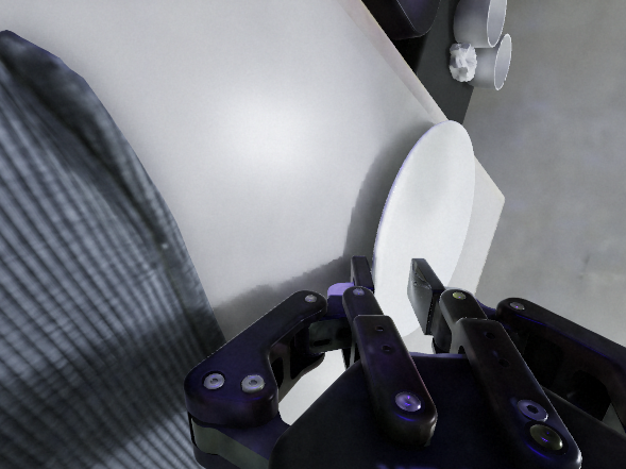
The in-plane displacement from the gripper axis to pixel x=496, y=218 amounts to 17cm to the right and 4cm down.
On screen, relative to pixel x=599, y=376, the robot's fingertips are higher.
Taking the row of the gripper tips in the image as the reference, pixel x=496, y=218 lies above it.
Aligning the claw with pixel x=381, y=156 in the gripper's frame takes 0cm to the left and 6cm up.
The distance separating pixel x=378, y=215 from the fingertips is 3cm.
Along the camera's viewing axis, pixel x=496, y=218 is 39cm out.
